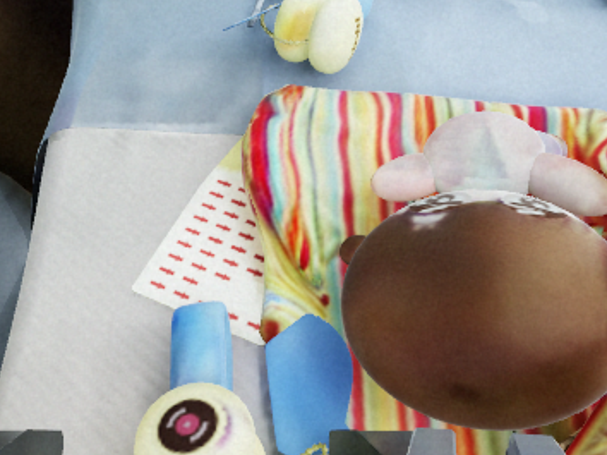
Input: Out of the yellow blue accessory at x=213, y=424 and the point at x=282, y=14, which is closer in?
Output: yellow blue accessory at x=213, y=424
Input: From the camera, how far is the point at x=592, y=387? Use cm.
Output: 23.1
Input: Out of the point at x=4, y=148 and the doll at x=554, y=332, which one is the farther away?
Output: point at x=4, y=148
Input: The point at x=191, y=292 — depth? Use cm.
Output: 30.4
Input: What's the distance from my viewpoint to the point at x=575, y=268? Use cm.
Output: 23.8
